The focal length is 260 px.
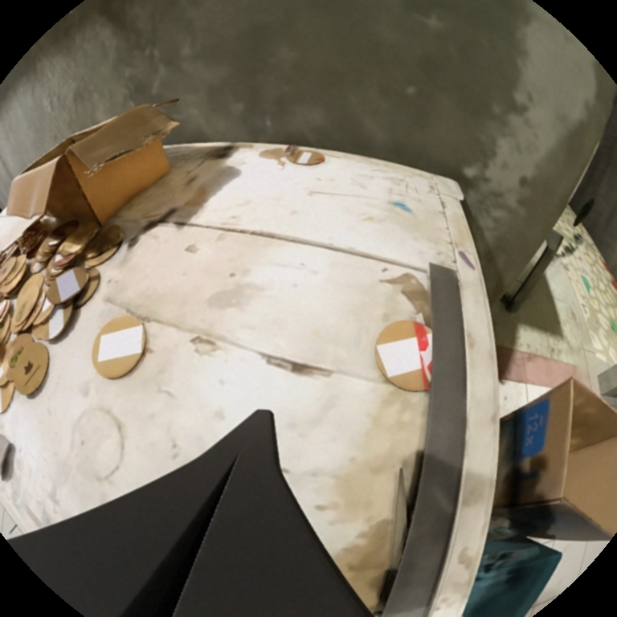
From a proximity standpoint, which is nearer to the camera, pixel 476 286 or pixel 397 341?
pixel 397 341

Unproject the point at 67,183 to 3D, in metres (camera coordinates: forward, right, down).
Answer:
(0.195, -0.291, -0.151)

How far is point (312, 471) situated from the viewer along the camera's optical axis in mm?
132

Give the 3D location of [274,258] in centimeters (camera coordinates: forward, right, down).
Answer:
(22.3, -2.9, -4.3)

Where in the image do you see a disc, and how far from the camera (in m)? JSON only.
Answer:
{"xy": [70, 247], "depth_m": 0.210}

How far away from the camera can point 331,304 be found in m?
0.20

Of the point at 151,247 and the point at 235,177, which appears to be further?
the point at 235,177

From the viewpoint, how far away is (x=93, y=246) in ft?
0.74

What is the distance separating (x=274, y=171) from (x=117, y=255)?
0.22 m

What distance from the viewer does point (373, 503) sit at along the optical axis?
12.1cm

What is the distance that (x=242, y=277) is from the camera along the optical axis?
0.21 metres

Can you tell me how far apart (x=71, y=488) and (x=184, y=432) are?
115 millimetres

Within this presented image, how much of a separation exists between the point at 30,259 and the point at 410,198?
1.788ft

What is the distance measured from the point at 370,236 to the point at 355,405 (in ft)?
0.53

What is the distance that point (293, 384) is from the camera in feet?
0.53

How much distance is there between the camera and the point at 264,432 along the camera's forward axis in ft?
0.18

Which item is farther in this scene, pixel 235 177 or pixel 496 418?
pixel 235 177

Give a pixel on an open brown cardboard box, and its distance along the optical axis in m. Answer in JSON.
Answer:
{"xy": [123, 160], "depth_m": 0.238}

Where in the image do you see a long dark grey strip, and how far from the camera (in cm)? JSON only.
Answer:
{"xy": [447, 460], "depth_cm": 12.8}

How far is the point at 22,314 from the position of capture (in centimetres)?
16.3
